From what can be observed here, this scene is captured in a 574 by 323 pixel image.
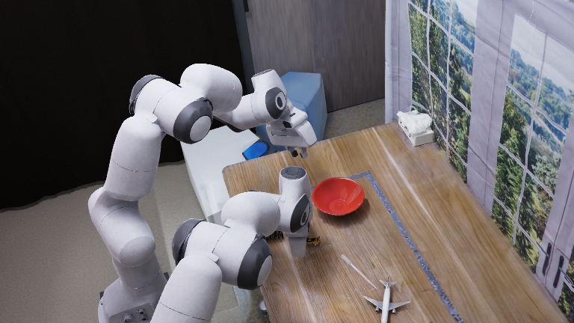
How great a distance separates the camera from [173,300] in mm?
1194

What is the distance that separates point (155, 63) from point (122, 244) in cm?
174.8

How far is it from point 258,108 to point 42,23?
1.486 m

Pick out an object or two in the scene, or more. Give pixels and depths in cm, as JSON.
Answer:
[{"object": "white box", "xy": [423, 139], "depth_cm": 216.8}, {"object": "white tissue", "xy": [416, 120], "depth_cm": 218.1}, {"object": "red bowl", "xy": [332, 194], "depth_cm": 202.8}]

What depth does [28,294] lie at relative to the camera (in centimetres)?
296.7

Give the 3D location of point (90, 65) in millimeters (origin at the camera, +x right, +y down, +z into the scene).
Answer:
(-936, -456, 2992)

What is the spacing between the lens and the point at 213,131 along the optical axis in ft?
10.667

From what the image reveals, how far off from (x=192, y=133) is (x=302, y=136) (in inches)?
19.81

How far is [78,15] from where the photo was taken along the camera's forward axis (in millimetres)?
2824

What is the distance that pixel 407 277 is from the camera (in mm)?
1788

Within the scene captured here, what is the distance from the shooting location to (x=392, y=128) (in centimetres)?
226.9

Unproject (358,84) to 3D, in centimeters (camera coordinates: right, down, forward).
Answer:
(41.9, -44.9, 369.1)

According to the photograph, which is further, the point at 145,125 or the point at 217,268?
the point at 145,125

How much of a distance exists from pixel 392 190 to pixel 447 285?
0.398 m

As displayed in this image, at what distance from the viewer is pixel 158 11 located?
2.933 metres

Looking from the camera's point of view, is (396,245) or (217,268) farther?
(396,245)

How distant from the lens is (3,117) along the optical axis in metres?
3.018

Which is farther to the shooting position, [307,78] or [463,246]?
[307,78]
